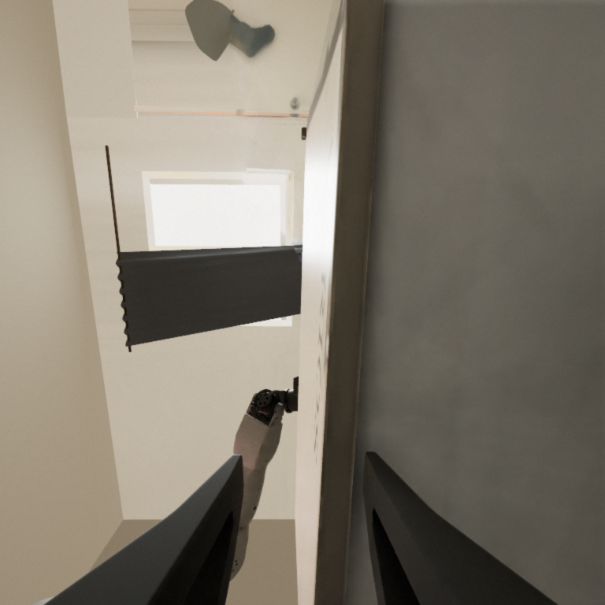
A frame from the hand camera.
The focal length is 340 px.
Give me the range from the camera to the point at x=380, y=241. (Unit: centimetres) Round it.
It's about 12 centimetres away.
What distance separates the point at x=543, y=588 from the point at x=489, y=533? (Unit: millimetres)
Looks like 34 millimetres.
